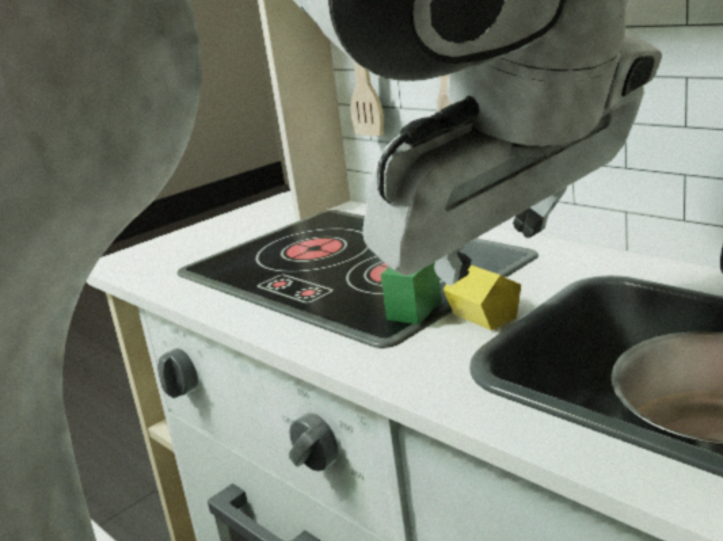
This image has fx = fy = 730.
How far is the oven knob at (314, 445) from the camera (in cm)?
51.2
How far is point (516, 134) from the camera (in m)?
0.379
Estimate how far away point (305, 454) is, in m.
0.502
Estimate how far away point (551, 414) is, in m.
0.405
